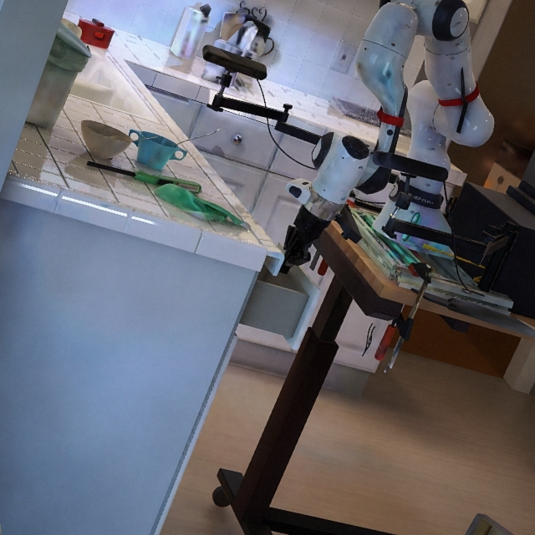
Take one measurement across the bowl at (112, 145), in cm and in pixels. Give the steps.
Actual size ~ 10.5 cm
Edge pixels: (82, 132), (125, 150)
Size in pixels = sqrt((125 - 82)**2 + (150 - 132)**2) = 47 px
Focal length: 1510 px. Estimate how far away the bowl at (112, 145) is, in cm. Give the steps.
Depth = focal length * actual size / size in pixels = 1510 * 10.5 / 47 = 337.3 cm
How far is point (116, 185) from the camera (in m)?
3.271
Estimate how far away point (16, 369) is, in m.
3.197
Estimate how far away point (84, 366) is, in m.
3.240
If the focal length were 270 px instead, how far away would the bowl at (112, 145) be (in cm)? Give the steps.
Depth = focal length * actual size / size in pixels = 270 * 10.5 / 47 = 60.3 cm
